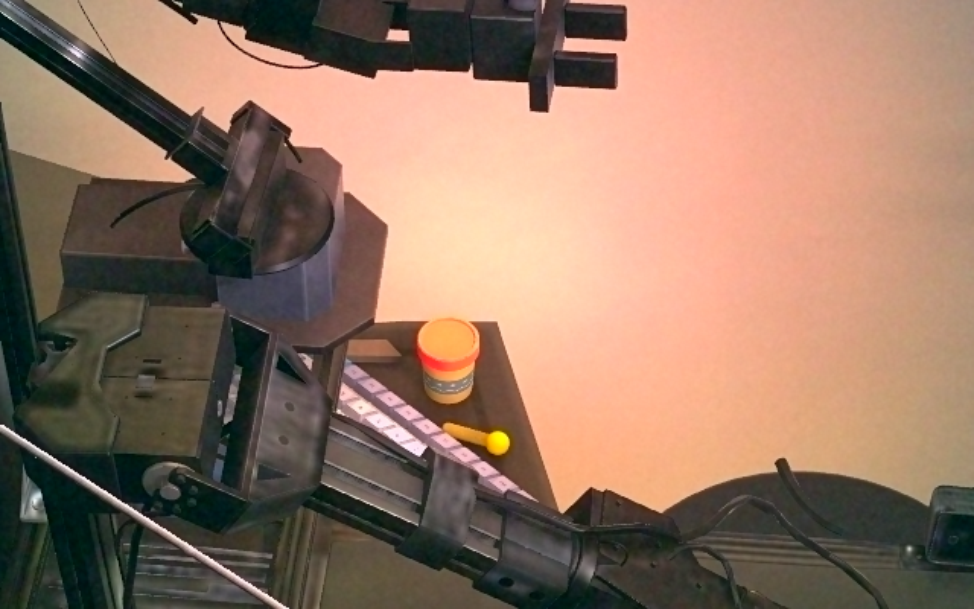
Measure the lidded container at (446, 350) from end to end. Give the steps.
Actual span ≈ 6.4 cm
Opposite edges: (448, 316), (448, 403)
Apparent span = 403 − 316 = 87 px
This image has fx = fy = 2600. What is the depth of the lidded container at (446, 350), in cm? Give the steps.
Depth = focal length × actual span / apparent span = 2600 × 6.4 / 87 = 191.3 cm
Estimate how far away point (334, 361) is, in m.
1.778
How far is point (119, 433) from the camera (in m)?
1.121
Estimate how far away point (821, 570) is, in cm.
167.8
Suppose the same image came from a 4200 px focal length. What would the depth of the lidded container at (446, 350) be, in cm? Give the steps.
Depth = focal length × actual span / apparent span = 4200 × 6.4 / 87 = 309.0 cm
